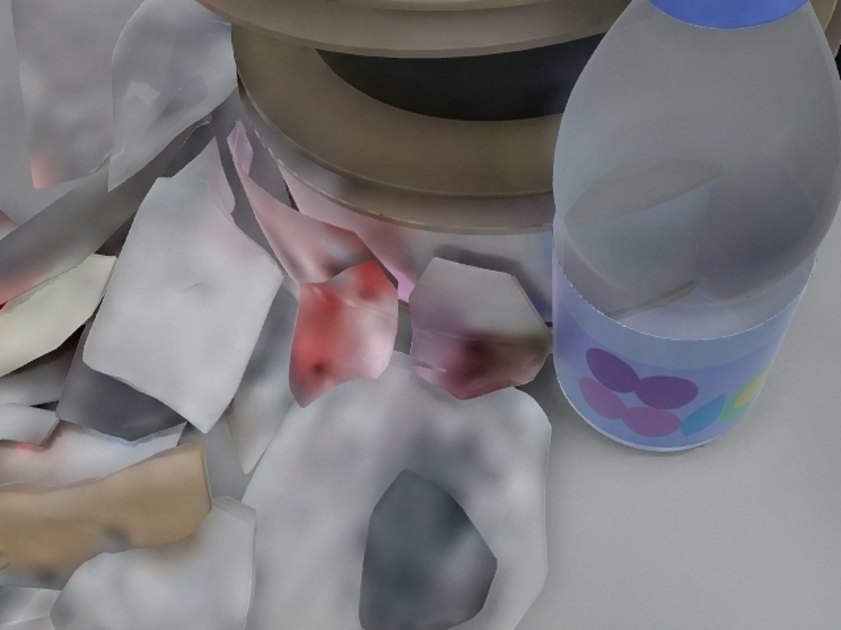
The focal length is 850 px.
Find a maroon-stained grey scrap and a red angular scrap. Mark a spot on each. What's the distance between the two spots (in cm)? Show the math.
Maroon-stained grey scrap: pixel (509, 330), depth ~ 25.7 cm
Red angular scrap: pixel (363, 306), depth ~ 24.9 cm
Difference across the image ~ 4.4 cm
Depth difference = 25.7 - 24.9 = 0.8 cm
Distance = sqrt(difference across the image**2 + depth difference**2) = sqrt(4.4**2 + 0.8**2) = 4.5 cm
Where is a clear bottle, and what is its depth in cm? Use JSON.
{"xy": [645, 145], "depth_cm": 15.7}
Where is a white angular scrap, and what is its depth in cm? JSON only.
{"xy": [189, 341], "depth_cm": 26.7}
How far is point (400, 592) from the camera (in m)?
0.233
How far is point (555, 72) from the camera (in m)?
0.230
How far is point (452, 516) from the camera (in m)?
0.247
